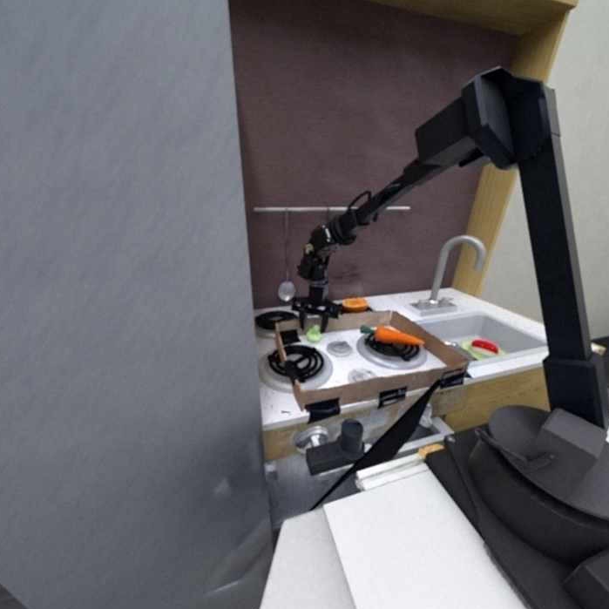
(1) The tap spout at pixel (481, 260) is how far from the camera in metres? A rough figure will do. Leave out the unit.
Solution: 0.57
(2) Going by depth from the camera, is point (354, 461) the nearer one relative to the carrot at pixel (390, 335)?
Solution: yep
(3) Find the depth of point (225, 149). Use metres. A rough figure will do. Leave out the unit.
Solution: 0.19
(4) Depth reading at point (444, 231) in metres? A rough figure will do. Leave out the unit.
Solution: 0.77
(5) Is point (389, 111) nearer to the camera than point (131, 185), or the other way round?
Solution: point (131, 185)
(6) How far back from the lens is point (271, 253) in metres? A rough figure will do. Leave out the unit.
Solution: 0.64
